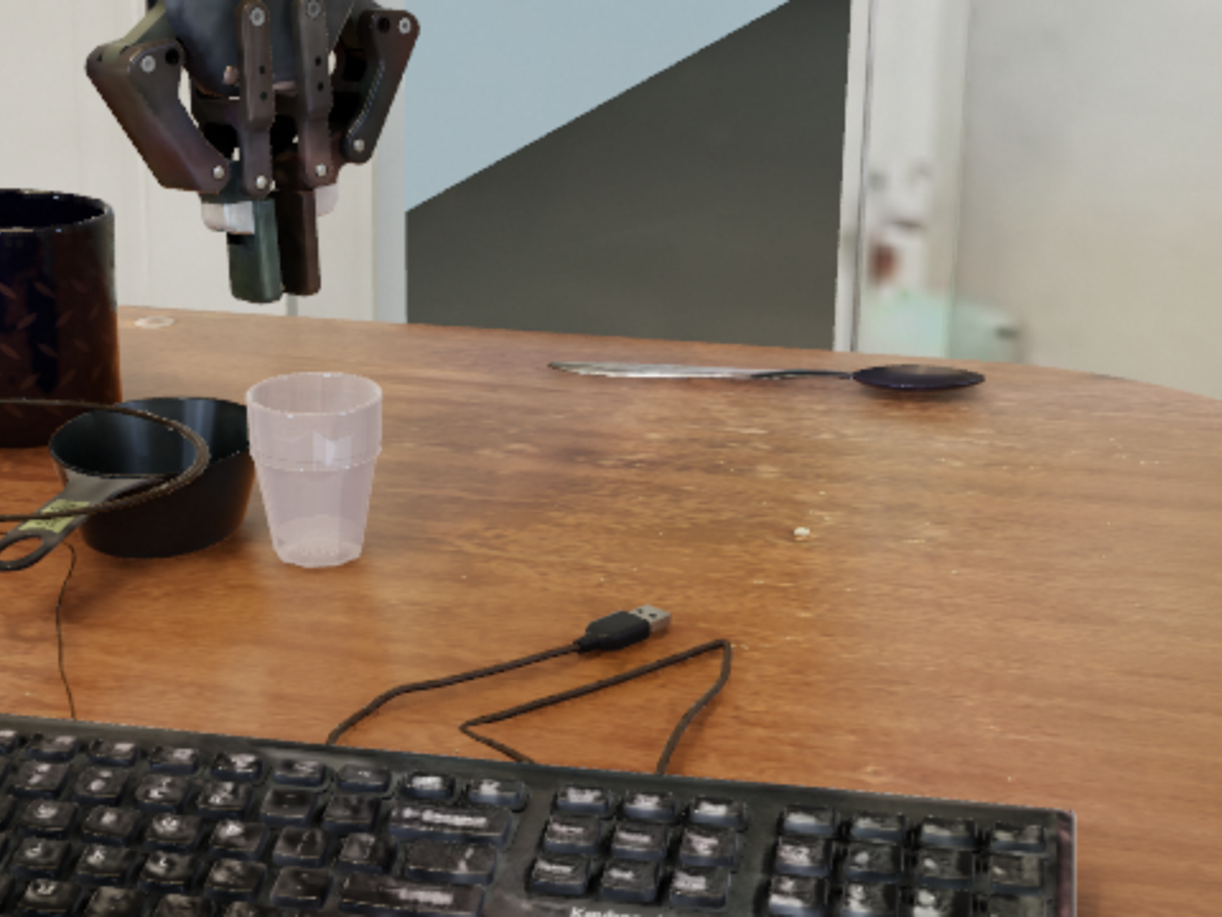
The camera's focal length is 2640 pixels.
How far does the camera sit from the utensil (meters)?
The utensil sits about 1.176 metres away.
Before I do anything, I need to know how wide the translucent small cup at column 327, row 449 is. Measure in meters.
Maybe 0.043 metres.
